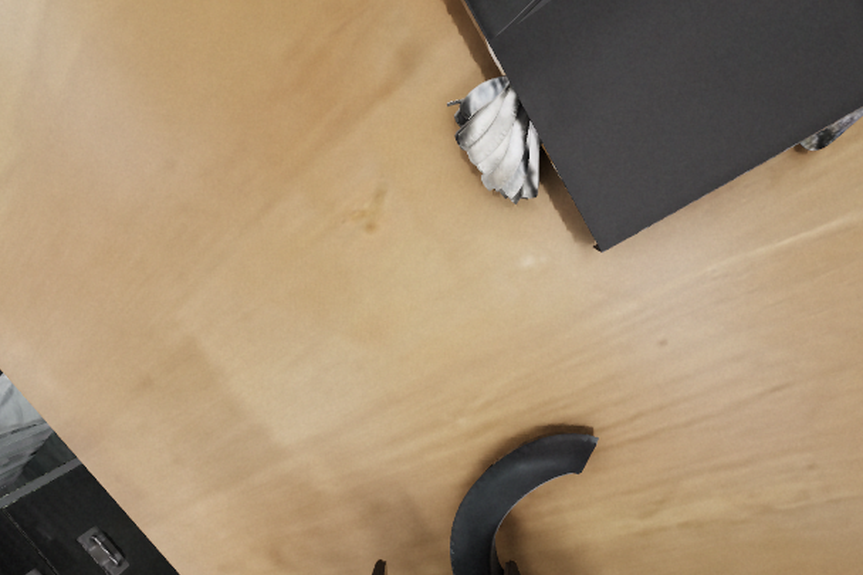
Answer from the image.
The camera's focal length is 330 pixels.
How far away along the pointing direction is the black curved band from the gripper fingertips? Answer in millimetres. Answer in a sentence.
Answer:
In the gripper's forward direction, the gap from the tips to the black curved band measures 12 mm.
right shift needed to reach the black curved band? Return a boolean.
Answer:
True
Distance from the jaw tips to the surface at [172, 70] along the approach axis? Answer in millimetres. Answer in a sentence.
Answer:
The forward distance from the fingertips along the gripper's pointing direction to the surface at [172, 70] is 57 mm.
Figure out whether the surface at [626, 259] lies left or right of the hand. Tell me briefly.
Answer:
Measured against the claw, the surface at [626, 259] lies right.
To point the jaws dead-on at the surface at [215, 60], how much should they move horizontally and vertically in the gripper's own frame? Answer in millimetres. Answer in a sentence.
Answer:
Depth aside, aligning with the surface at [215, 60] needs a move of 67 mm left and 144 mm up.
If the end effector should aim straight at the surface at [172, 70], what in-plane move is needed? Answer in millimetres. Answer in a sentence.
Answer:
To face the surface at [172, 70] head-on, the hand should translate 83 mm left and 143 mm up.
